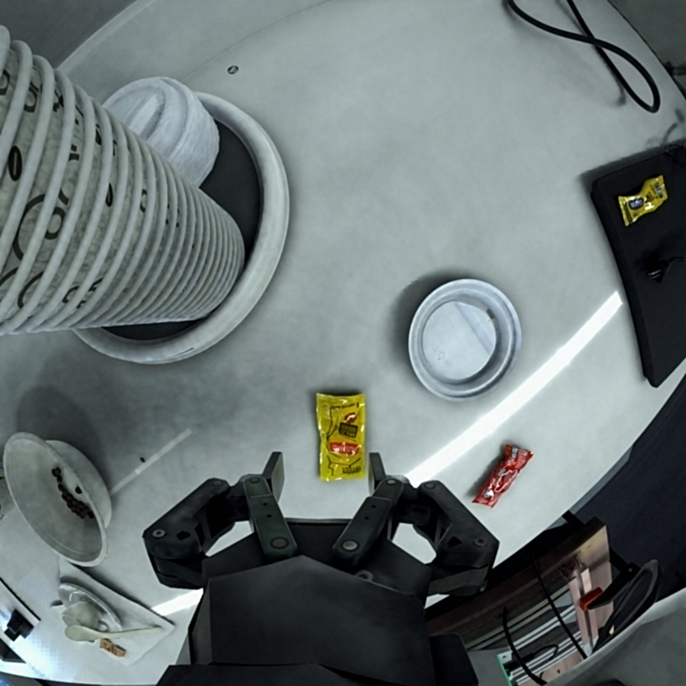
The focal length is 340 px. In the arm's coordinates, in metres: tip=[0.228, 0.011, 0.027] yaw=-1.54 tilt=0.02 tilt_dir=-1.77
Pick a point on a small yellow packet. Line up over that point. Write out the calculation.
Small yellow packet: pixel (343, 443)
Going straight down, the gripper lands at: (328, 434)
Gap right in the picture ≈ 0.012 m
Gap up in the picture ≈ -0.007 m
Picture right, in the arm's axes = (cos(yaw), sin(yaw)) = (cos(-1.54), sin(-1.54)) = (0.031, -1.000)
Picture up, in the arm's axes = (-sin(yaw), cos(yaw)) = (1.000, 0.031)
Move = gap right × picture right + gap up × picture up = 0.012 × (0.031, -1.000) + (-0.007) × (1.000, 0.031) = (-0.007, -0.012) m
Target = tip + move = (0.228, 0.011) + (-0.007, -0.012) = (0.221, -0.001) m
Length of the move = √((-0.007)² + (-0.012)²) = 0.014 m
Lined up to begin with (within 0.02 m)? 0.014 < 0.02, so yes
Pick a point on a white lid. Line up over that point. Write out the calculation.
White lid: pixel (465, 361)
Going straight down, the gripper lands at: (328, 434)
Gap right in the picture ≈ 0.110 m
Gap up in the picture ≈ 0.056 m
Picture right, in the arm's axes = (cos(yaw), sin(yaw)) = (cos(-1.54), sin(-1.54)) = (0.031, -1.000)
Picture up, in the arm's axes = (-sin(yaw), cos(yaw)) = (1.000, 0.031)
Move = gap right × picture right + gap up × picture up = 0.110 × (0.031, -1.000) + 0.056 × (1.000, 0.031) = (0.059, -0.108) m
Target = tip + move = (0.228, 0.011) + (0.059, -0.108) = (0.287, -0.097) m
Length of the move = √(0.059² + (-0.108)²) = 0.123 m
Lined up to begin with (within 0.02 m)? 0.123 ≥ 0.02, so no
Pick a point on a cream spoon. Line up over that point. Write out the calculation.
Cream spoon: pixel (122, 633)
Going straight down, the gripper lands at: (328, 434)
Gap right in the picture ≈ -0.283 m
Gap up in the picture ≈ -0.309 m
Picture right, in the arm's axes = (cos(yaw), sin(yaw)) = (cos(-1.54), sin(-1.54)) = (0.031, -1.000)
Picture up, in the arm's axes = (-sin(yaw), cos(yaw)) = (1.000, 0.031)
Move = gap right × picture right + gap up × picture up = -0.283 × (0.031, -1.000) + (-0.309) × (1.000, 0.031) = (-0.318, 0.273) m
Target = tip + move = (0.228, 0.011) + (-0.318, 0.273) = (-0.090, 0.284) m
Length of the move = √((-0.318)² + 0.273²) = 0.419 m
Lined up to begin with (within 0.02 m)? 0.419 ≥ 0.02, so no
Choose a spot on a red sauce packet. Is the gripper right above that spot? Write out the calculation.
Red sauce packet: pixel (506, 470)
Going straight down, the gripper lands at: (328, 434)
Gap right in the picture ≈ 0.159 m
Gap up in the picture ≈ -0.045 m
Picture right, in the arm's axes = (cos(yaw), sin(yaw)) = (cos(-1.54), sin(-1.54)) = (0.031, -1.000)
Picture up, in the arm's axes = (-sin(yaw), cos(yaw)) = (1.000, 0.031)
Move = gap right × picture right + gap up × picture up = 0.159 × (0.031, -1.000) + (-0.045) × (1.000, 0.031) = (-0.040, -0.160) m
Target = tip + move = (0.228, 0.011) + (-0.040, -0.160) = (0.188, -0.149) m
Length of the move = √((-0.040)² + (-0.160)²) = 0.165 m
Lined up (within 0.02 m)? 0.165 ≥ 0.02, so no
